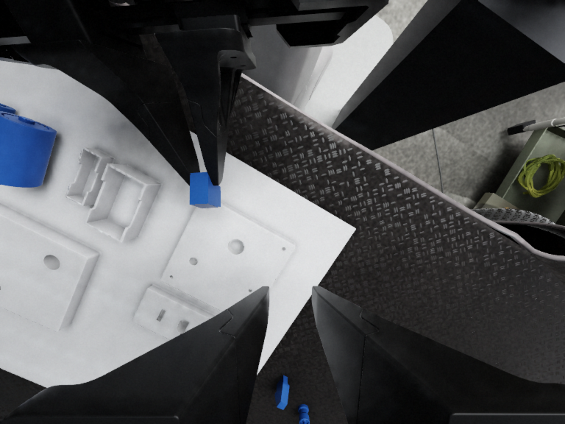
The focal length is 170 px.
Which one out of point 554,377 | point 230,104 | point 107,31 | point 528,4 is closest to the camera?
point 107,31

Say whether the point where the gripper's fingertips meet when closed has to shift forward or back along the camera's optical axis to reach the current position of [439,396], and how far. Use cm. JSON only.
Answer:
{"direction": "back", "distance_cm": 7.1}

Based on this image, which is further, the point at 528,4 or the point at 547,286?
the point at 547,286

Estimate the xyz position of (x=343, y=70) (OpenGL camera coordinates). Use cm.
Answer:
(23.6, 55.0, -66.0)

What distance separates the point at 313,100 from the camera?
67.9 centimetres

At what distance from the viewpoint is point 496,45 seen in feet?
0.581

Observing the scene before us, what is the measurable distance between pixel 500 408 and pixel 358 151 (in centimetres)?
18.5

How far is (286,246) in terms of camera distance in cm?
18.0

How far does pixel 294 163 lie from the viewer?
0.593 feet

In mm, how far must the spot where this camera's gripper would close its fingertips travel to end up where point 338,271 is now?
123

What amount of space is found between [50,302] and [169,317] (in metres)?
0.127

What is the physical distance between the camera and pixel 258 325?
67 millimetres

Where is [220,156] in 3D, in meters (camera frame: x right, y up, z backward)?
(-0.040, 0.035, -0.108)

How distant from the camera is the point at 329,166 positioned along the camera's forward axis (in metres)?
0.181

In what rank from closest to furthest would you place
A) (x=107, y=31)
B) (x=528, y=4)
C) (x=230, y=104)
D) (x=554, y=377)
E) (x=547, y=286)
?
(x=107, y=31)
(x=230, y=104)
(x=528, y=4)
(x=547, y=286)
(x=554, y=377)

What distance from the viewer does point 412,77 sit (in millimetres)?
256

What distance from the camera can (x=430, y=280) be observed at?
20.2 centimetres

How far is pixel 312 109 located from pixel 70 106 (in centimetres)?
68.8

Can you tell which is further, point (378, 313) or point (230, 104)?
point (378, 313)

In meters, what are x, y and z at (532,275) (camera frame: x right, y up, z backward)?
(0.296, -0.075, -0.201)

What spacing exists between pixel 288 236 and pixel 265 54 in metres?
0.315

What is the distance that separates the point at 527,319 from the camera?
210mm

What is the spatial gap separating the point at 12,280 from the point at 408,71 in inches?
21.88

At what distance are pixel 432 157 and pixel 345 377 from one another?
1.248m

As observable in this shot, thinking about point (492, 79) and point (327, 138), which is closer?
point (327, 138)

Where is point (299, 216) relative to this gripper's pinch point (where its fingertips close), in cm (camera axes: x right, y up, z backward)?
(1.4, 4.2, -8.5)

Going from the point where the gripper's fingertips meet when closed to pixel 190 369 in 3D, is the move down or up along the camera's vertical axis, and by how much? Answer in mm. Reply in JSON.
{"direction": "up", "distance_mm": 16}
